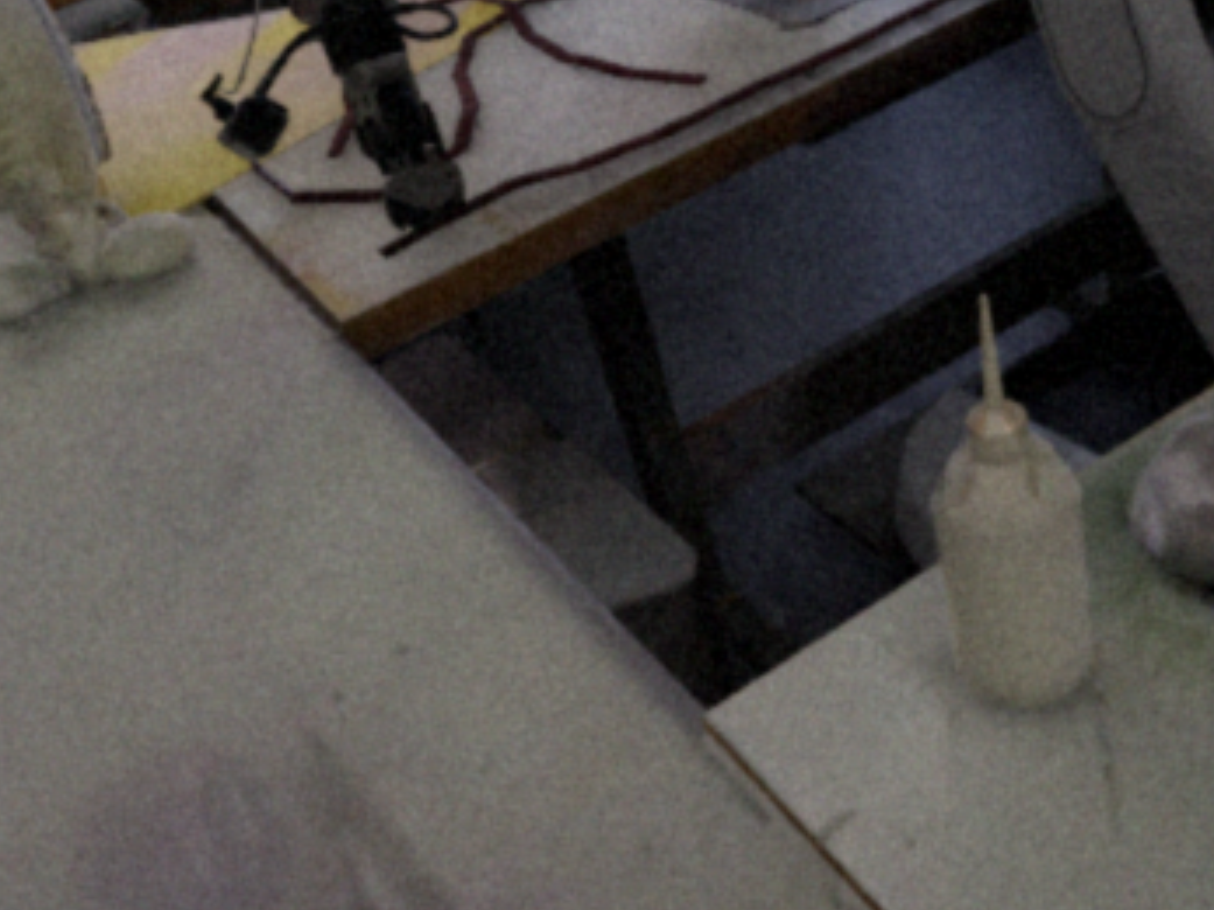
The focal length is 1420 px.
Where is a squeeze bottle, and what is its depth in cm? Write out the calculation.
Position in the image: (998, 586)
Opposite edges: (931, 507), (1080, 494)
Apparent size = √((1080 − 931)² + (507 − 494)²) = 150 px
True size ≈ 6.1 cm
Distance = focal length × true size ÷ apparent size = 1420 × 6.1 ÷ 150 = 57.7 cm
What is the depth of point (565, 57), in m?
1.33
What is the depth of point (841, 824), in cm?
61.3
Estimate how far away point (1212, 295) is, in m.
1.07
